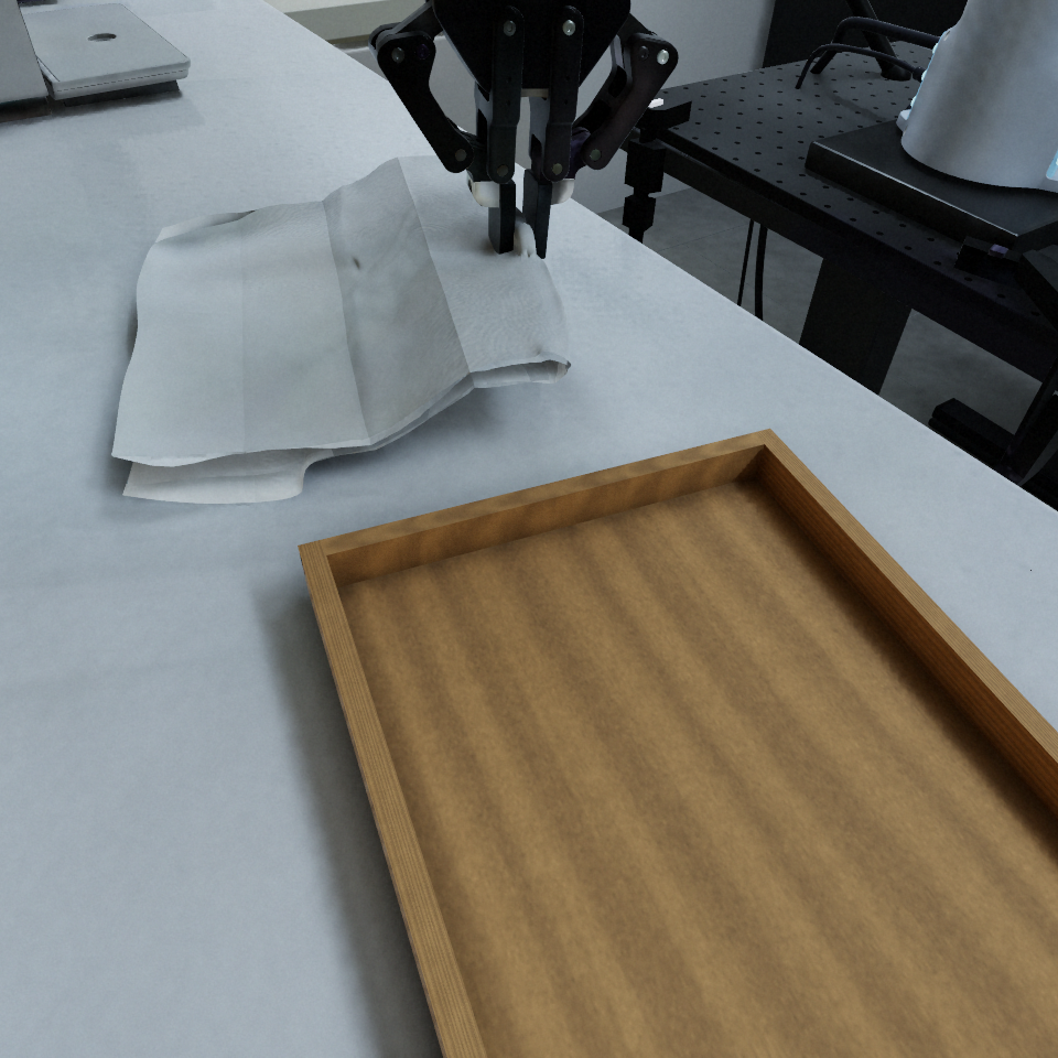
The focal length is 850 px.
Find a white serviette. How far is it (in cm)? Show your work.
Position in the image: (282, 319)
Edge pixels: (121, 394), (546, 266)
Span in the image = √((546 - 121)² + (394 - 266)²) = 444 px
True span ≈ 19.3 cm
Distance = focal length × true span / span in the image = 850 × 19.3 / 444 = 36.9 cm
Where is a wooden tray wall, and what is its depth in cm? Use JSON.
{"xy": [459, 525], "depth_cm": 30.1}
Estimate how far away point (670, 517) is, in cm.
33.1
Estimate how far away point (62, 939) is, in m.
0.220
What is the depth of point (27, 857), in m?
0.235
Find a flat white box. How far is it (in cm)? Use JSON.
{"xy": [78, 45], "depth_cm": 65.4}
